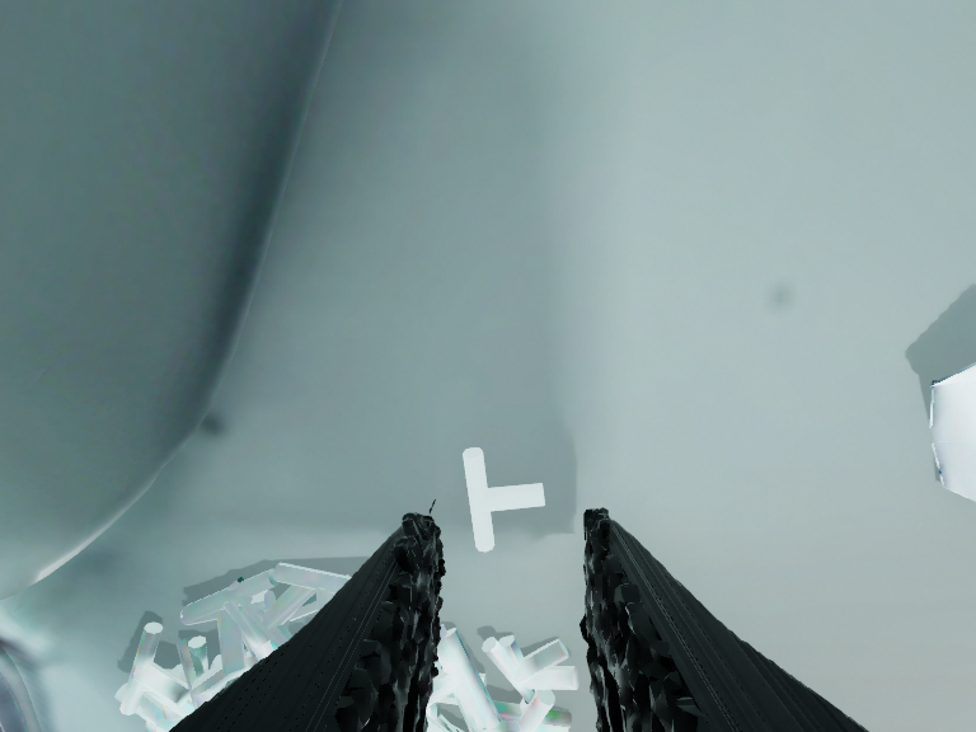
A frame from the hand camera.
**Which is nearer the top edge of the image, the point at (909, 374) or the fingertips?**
the point at (909, 374)

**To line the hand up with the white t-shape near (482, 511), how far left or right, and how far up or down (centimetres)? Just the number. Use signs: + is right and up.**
[-0.4, +0.1]

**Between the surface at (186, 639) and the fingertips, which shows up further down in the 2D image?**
the surface at (186, 639)

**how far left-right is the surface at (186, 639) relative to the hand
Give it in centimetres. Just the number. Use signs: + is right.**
-6.0

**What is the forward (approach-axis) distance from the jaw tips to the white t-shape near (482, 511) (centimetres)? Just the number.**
0.7

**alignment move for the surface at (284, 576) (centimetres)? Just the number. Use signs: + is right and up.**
[-3.9, -1.3]

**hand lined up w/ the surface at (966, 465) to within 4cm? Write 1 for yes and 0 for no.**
0

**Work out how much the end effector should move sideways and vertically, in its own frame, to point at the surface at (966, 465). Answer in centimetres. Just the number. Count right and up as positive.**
[+7.1, +1.0]

